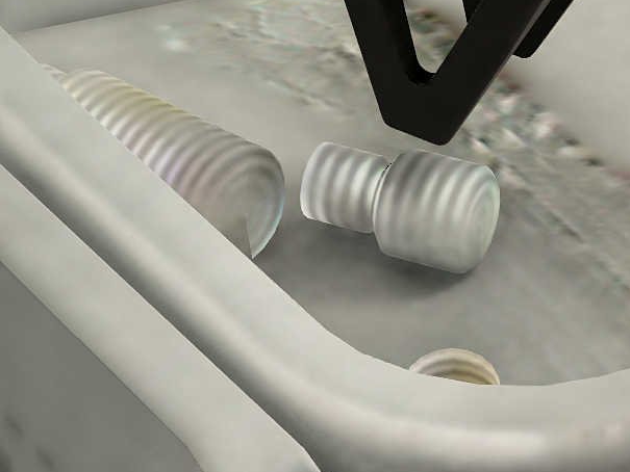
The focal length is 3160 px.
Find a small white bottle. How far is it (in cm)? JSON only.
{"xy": [426, 195], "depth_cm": 66.8}
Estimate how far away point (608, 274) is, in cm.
68.1
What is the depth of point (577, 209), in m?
0.705
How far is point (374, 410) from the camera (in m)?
0.449
